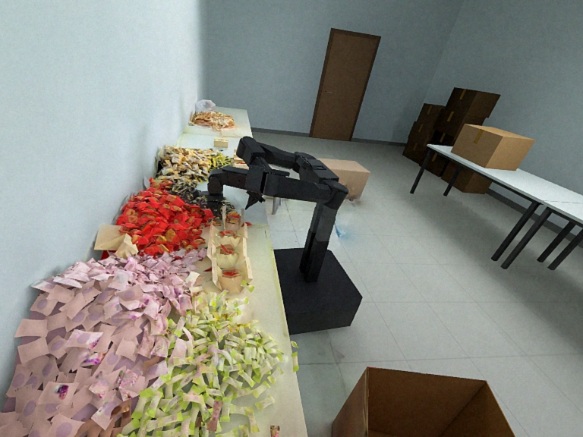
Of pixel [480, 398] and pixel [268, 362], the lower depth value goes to pixel [268, 362].
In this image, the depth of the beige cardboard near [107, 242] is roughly 0.93 m.
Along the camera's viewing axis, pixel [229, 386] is 0.70 m out.
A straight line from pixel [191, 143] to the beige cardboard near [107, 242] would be 1.64 m long.
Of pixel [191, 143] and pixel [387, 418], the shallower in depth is pixel [387, 418].
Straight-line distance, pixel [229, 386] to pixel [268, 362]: 0.12 m.
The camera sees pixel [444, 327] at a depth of 2.05 m.
